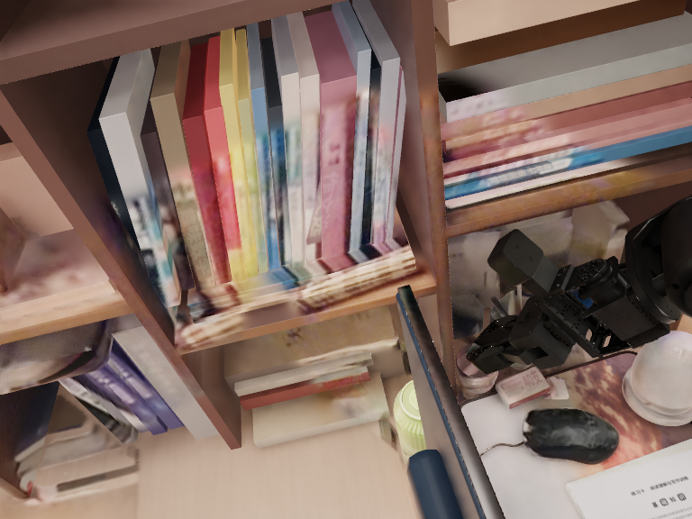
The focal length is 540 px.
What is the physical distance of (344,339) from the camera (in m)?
0.819

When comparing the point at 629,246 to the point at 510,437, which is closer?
the point at 629,246

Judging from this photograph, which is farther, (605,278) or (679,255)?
(605,278)

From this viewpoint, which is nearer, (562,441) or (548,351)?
(548,351)

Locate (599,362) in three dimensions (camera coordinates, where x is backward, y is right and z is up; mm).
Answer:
(-824, 384, -156)

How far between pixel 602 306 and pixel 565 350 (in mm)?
98

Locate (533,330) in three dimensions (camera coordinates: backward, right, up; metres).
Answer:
(-0.630, 0.217, -0.082)

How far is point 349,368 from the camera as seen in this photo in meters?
0.819

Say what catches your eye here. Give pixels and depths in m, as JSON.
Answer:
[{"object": "computer monitor", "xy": [459, 486], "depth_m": 0.374}, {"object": "black mouse", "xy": [587, 431], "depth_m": 0.717}]

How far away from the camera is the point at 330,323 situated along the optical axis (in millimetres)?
846

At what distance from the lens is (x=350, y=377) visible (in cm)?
82.5

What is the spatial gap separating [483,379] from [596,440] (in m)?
0.162

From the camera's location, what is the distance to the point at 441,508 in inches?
16.77

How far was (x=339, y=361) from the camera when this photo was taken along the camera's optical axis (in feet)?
2.674

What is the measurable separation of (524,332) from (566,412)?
18.0 centimetres

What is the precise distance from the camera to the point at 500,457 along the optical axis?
2.462 feet

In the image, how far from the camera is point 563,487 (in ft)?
2.325

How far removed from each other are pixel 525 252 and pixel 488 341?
210 mm
